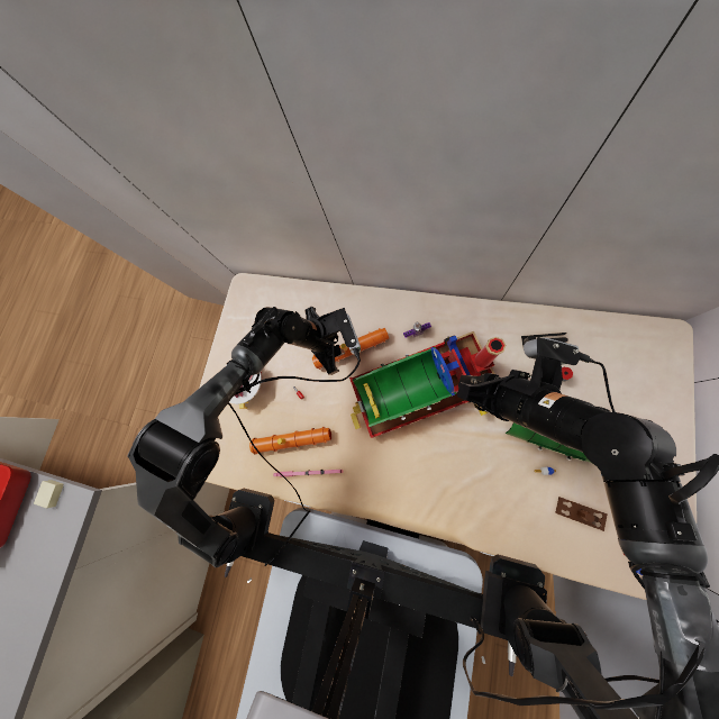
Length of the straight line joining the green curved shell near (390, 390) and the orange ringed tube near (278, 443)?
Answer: Approximately 30.0 cm.
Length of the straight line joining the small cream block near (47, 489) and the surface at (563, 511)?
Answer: Approximately 133.7 cm.
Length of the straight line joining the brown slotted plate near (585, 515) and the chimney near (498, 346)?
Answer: Approximately 39.4 cm.
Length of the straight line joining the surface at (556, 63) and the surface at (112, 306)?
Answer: Approximately 240.7 cm.
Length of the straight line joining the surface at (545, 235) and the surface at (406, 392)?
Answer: Approximately 41.0 cm.
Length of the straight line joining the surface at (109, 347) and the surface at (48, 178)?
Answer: Approximately 127.7 cm.
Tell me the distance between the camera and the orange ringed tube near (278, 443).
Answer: Somewhere near 75.1 cm.
